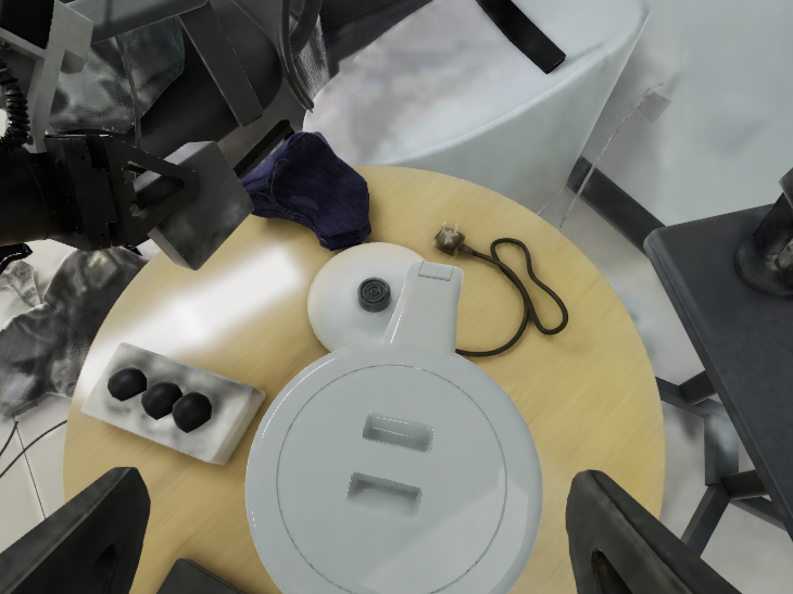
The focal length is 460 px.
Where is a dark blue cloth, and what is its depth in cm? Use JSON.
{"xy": [311, 186], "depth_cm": 54.0}
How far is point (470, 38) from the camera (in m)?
1.027
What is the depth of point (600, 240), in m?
1.304
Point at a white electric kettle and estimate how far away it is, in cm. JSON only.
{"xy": [448, 528], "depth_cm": 19.0}
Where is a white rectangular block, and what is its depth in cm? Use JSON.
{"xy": [196, 424], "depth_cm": 43.1}
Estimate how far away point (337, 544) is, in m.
0.191
